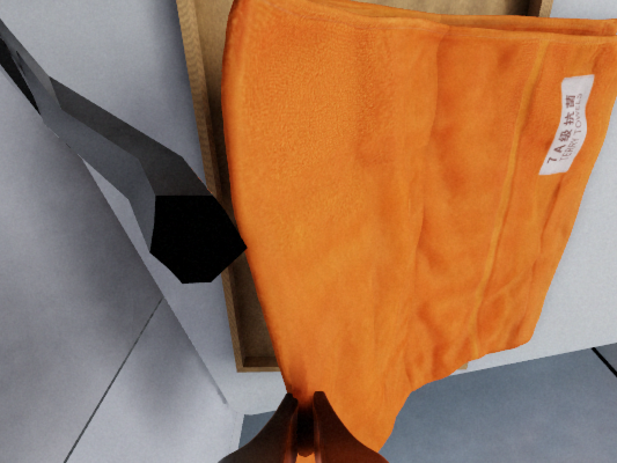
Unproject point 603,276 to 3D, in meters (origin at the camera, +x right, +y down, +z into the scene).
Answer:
(0.320, 0.048, 0.398)

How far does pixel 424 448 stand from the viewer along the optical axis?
0.52 meters

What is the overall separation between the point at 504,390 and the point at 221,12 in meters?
0.62

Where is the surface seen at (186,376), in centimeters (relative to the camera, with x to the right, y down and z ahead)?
(-14.6, 17.4, 44.3)

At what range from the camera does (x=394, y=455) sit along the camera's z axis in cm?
51.8

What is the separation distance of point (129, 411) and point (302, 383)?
0.26 meters

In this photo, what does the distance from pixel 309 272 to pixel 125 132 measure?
159 mm

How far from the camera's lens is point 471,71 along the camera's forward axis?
0.824 feet

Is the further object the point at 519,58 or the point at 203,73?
the point at 203,73

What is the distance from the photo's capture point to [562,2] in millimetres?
284

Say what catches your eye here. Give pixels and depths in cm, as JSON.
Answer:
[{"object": "wooden tray", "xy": [197, 74], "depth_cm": 28.7}, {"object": "orange towel", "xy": [448, 166], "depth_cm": 28.1}]

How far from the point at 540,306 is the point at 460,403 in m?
0.25

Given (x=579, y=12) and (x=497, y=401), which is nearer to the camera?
(x=579, y=12)

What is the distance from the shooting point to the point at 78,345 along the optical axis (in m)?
0.31

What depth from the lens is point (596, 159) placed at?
327mm

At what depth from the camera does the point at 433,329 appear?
0.36 meters

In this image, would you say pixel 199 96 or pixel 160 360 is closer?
pixel 199 96

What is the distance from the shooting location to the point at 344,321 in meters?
0.21
